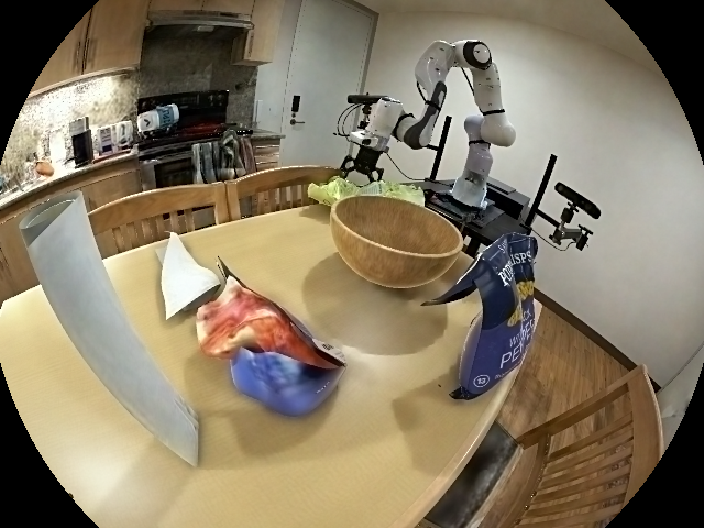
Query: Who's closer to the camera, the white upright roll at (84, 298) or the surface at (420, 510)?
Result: The white upright roll at (84, 298)
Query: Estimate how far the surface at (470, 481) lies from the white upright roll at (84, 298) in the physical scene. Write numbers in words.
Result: Seven hundred seventy-four millimetres
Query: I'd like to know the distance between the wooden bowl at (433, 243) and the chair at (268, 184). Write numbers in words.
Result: Five hundred twenty millimetres
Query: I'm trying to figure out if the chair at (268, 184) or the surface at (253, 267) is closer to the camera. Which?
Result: The surface at (253, 267)
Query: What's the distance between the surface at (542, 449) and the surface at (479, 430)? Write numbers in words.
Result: Four hundred seventy-one millimetres
